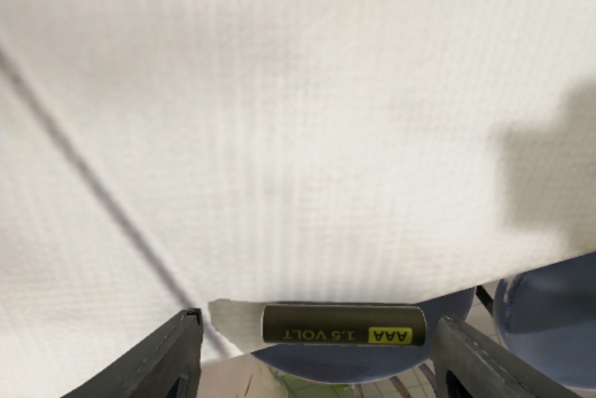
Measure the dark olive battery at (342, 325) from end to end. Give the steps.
Actual size ≈ 4.3 cm
Opposite edges: (261, 324), (427, 327)
Size in pixels = √((427 - 261)² + (327 - 324)²) = 166 px
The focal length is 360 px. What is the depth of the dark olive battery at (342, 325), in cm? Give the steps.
Depth = focal length × actual size / size in pixels = 360 × 4.3 / 166 = 9.3 cm
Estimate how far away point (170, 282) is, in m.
0.10
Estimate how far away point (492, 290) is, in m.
1.53
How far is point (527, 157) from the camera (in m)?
0.08
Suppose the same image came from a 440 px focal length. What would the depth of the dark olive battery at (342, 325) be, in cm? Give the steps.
Depth = focal length × actual size / size in pixels = 440 × 4.3 / 166 = 11.4 cm
